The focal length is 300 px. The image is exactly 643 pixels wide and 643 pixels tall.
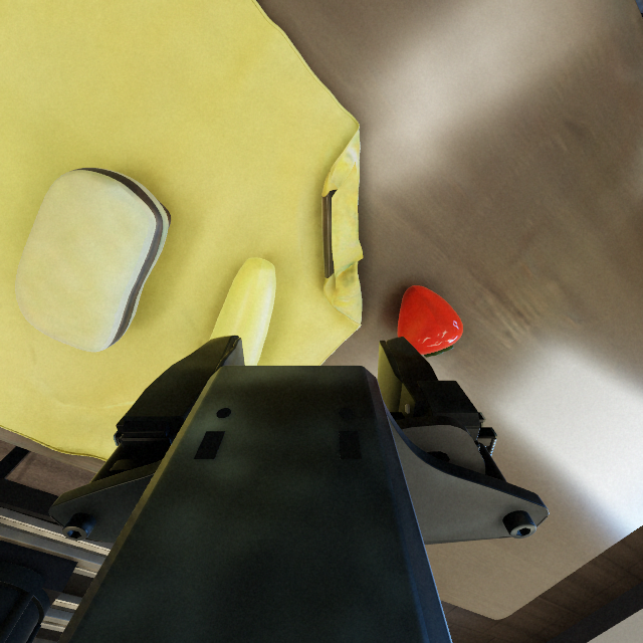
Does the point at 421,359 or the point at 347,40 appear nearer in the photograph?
the point at 421,359

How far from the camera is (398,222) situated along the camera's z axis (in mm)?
189

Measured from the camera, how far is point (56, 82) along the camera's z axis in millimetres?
140

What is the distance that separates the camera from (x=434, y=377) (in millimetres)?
84

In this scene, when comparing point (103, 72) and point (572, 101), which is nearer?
point (103, 72)

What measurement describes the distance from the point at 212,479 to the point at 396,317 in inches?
7.73

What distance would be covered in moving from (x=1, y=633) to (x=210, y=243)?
30.6 cm

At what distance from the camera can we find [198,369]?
0.289 feet

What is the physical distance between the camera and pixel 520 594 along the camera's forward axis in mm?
408

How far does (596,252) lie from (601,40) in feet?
0.412

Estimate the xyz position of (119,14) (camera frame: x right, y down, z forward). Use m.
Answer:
(-0.091, -0.137, 0.134)

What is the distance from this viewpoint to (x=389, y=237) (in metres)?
0.192

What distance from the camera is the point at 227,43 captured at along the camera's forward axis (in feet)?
0.470

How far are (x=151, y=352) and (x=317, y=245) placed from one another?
130 millimetres

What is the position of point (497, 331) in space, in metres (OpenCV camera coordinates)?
(0.137, 0.007, 0.232)

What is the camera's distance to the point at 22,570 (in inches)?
9.17

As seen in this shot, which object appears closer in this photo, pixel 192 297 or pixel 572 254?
pixel 192 297
